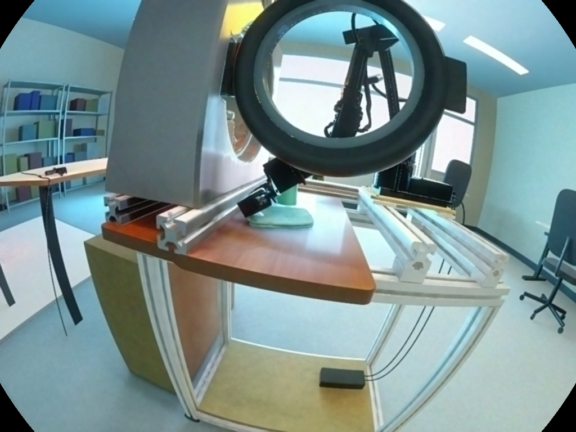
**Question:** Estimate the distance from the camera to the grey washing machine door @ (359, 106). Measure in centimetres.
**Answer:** 21

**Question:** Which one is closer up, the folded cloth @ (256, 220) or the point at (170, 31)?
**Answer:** point at (170, 31)

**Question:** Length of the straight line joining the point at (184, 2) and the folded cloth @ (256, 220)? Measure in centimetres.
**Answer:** 33

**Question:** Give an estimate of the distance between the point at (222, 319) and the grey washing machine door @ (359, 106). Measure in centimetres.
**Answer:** 81

